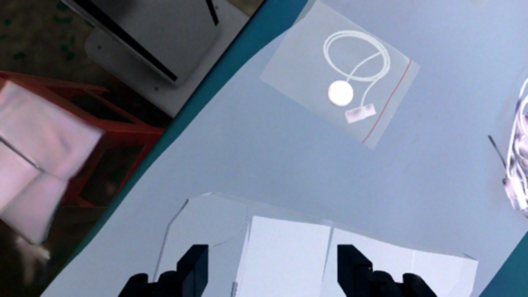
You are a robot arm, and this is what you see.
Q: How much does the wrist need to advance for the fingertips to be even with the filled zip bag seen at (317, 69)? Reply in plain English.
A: Roughly 147 mm.
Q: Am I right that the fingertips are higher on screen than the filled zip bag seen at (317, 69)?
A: No.
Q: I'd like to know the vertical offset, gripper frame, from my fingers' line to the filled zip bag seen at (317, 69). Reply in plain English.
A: A correction of 146 mm up.
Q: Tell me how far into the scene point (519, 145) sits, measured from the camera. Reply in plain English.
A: Close to 257 mm.
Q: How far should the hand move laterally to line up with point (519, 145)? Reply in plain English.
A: 272 mm to the right.
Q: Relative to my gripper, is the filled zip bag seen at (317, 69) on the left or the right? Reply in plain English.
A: Right, judging by the image.
